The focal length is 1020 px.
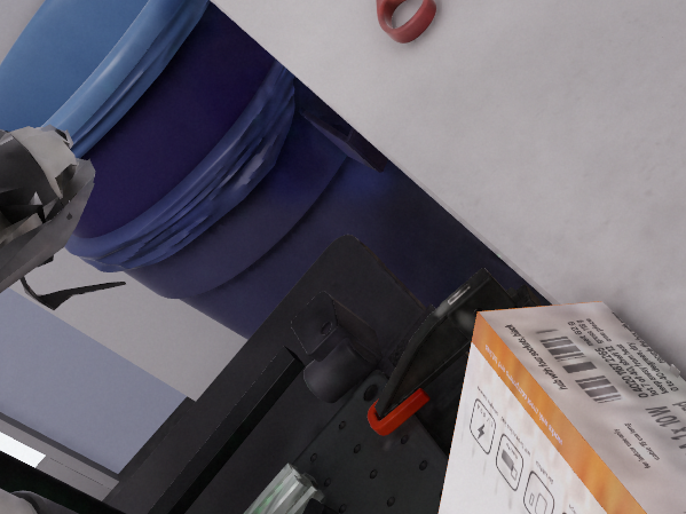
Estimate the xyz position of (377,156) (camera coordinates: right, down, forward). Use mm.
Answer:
(41, -119, 1217)

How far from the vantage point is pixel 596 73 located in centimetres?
39.6

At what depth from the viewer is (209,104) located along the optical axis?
1219 mm

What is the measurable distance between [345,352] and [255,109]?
2.228 ft

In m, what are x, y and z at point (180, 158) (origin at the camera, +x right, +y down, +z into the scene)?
(-0.193, -0.117, 1.235)

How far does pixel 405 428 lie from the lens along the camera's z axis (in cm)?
54.2

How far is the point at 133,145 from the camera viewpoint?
1214mm

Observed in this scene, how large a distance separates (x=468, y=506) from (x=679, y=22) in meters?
0.196

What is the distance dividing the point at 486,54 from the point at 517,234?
12.1 centimetres

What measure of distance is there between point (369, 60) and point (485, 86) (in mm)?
112

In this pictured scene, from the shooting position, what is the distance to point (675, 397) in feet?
0.871

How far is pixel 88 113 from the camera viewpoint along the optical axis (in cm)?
116.0

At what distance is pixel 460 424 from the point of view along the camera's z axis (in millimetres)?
311

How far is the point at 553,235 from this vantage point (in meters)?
0.359

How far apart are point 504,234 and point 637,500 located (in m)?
0.167

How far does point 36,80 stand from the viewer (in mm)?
1567

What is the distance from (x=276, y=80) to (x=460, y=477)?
3.166ft

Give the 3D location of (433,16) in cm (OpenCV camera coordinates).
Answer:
(4.5, -12.0, 51.6)
